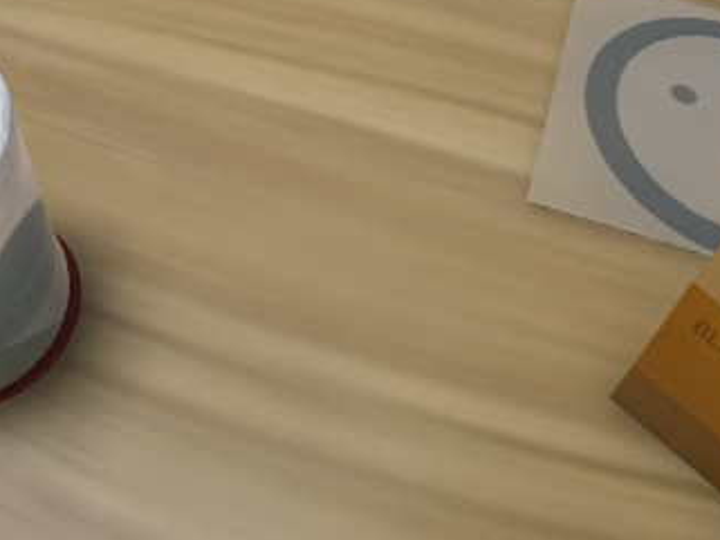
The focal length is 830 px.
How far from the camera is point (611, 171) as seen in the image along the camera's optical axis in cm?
35.4

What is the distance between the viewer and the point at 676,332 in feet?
0.809

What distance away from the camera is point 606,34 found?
409 mm

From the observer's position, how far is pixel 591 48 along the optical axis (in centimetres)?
40.2

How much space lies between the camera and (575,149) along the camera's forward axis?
360mm

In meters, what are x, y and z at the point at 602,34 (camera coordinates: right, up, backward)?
(0.129, 0.121, -0.409)

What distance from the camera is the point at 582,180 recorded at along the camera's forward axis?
1.147ft

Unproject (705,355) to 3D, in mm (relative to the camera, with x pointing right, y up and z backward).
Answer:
(107, -29, -242)

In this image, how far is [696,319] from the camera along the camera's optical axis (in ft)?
0.776

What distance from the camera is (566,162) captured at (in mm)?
355

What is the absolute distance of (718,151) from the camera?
0.367 m

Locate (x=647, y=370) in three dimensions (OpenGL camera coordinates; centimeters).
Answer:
(9.7, -3.6, -26.8)
